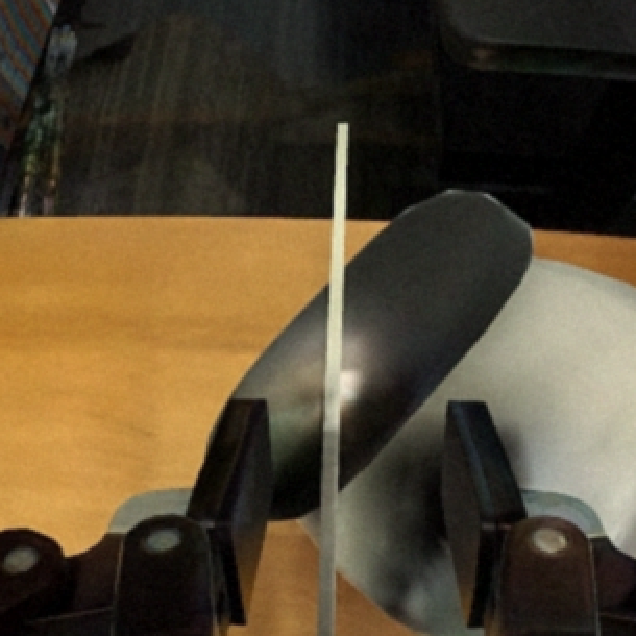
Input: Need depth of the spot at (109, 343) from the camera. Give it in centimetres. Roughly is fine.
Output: 31 cm
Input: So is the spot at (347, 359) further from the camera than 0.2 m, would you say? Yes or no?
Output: no
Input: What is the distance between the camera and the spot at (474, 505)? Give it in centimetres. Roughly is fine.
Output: 9 cm
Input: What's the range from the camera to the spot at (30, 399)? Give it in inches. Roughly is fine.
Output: 12 in
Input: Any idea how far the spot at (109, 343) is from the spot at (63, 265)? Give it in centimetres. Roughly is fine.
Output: 5 cm
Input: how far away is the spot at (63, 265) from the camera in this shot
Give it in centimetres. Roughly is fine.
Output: 32 cm
